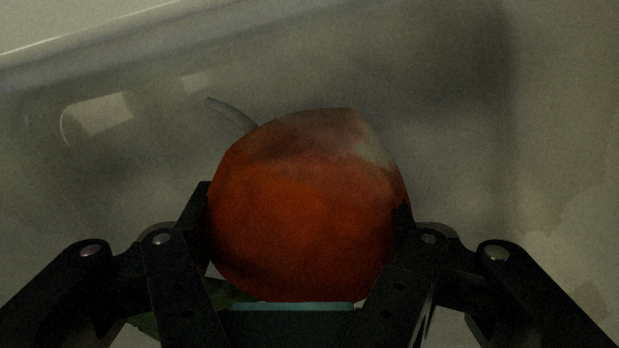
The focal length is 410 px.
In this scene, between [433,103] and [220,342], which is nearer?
[220,342]

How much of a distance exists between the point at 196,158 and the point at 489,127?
0.14m

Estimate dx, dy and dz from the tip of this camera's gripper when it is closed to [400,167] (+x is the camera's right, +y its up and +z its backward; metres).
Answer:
(0.047, 0.012, -0.022)

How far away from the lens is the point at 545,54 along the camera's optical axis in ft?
0.41

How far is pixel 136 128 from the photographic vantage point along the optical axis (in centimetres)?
20.4

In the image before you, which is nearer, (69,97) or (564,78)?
(564,78)

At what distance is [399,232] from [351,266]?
0.02m

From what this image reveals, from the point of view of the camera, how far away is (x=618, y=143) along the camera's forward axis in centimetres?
10.0

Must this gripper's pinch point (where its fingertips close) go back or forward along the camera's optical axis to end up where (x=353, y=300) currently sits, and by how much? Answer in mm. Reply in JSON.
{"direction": "back", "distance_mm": 29}

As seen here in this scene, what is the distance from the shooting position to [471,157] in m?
0.19

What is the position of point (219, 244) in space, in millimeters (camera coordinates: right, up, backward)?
(-30, -23, -135)

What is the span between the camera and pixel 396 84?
175 millimetres

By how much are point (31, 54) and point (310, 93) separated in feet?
0.38

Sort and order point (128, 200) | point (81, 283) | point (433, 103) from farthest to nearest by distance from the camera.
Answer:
point (128, 200) > point (433, 103) > point (81, 283)

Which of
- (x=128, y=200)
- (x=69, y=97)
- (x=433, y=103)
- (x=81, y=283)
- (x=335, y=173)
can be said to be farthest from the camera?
(x=128, y=200)

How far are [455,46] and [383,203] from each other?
0.249ft

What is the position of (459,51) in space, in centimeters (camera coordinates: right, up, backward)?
(6.1, 4.9, -16.5)

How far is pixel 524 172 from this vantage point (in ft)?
0.55

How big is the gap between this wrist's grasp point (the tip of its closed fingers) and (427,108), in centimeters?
6.7

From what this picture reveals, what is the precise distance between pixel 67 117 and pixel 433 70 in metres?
0.18

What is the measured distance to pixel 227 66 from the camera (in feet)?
0.60

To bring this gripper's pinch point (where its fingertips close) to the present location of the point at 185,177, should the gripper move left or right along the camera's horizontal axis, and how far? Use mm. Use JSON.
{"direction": "left", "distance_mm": 61}

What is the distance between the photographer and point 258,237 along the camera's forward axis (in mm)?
128

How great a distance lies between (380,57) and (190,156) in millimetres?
105

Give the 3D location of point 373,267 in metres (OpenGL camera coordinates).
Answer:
(0.022, -0.032, -0.138)

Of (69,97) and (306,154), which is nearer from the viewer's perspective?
(306,154)

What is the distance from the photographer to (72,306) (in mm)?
100
